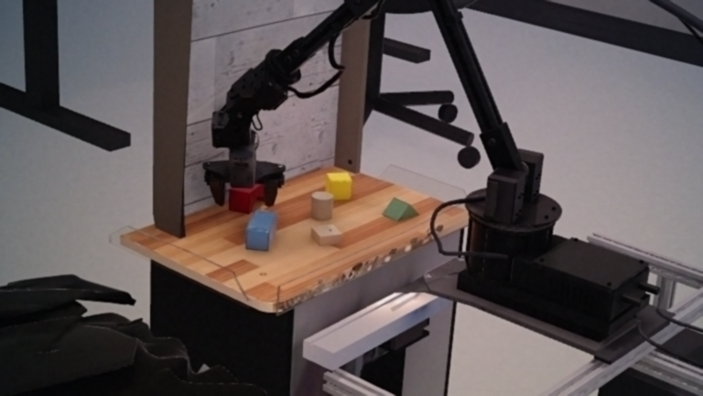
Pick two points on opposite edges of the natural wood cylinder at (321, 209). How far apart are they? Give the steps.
True size ≈ 3.8 cm
Edges: (321, 191), (321, 220)
Apparent size = 220 − 191 = 29 px
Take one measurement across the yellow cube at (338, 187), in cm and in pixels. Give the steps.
True size ≈ 3.7 cm
Edges: (338, 173), (338, 200)
Apparent size = 200 − 173 = 27 px
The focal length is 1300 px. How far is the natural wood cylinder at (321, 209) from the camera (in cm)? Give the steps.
Distance from the camera = focal length × true size ÷ apparent size = 1300 × 3.8 ÷ 29 = 170.3 cm
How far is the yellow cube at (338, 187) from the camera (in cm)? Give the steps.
Distance from the camera = focal length × true size ÷ apparent size = 1300 × 3.7 ÷ 27 = 178.1 cm
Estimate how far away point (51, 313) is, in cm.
135.9
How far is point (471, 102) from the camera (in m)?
1.386
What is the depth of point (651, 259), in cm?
164.4
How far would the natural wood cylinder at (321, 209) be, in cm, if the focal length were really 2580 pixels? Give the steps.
Distance from the camera = focal length × true size ÷ apparent size = 2580 × 3.8 ÷ 29 = 338.1 cm
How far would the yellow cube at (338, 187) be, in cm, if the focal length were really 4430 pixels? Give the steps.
Distance from the camera = focal length × true size ÷ apparent size = 4430 × 3.7 ÷ 27 = 607.1 cm
